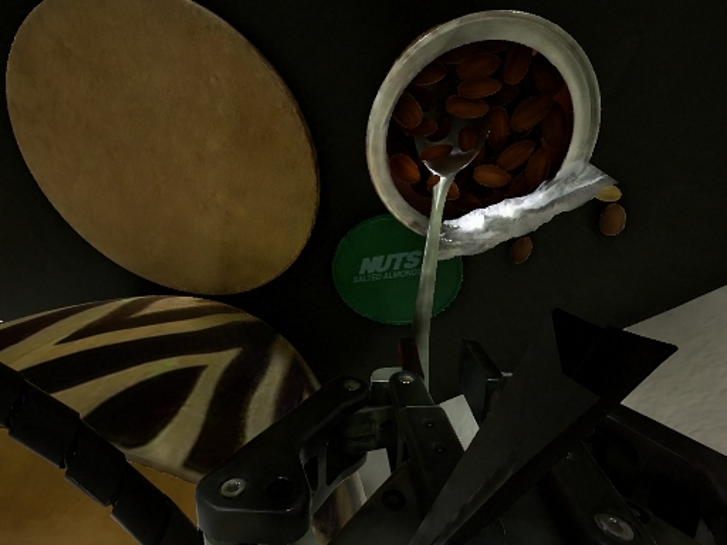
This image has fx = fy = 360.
**Range to the round tan board near (193,215)?**
23.0 centimetres

**10 centimetres — is the spilt almond near (618,219) closer than that to the camera?**
no

**I need the actual distance from the spilt almond near (618,219) to the spoon near (426,276), not the on-screen one.**
12.7 centimetres

**What distance is the spoon near (426,276) from the camera at?**
16.1 centimetres

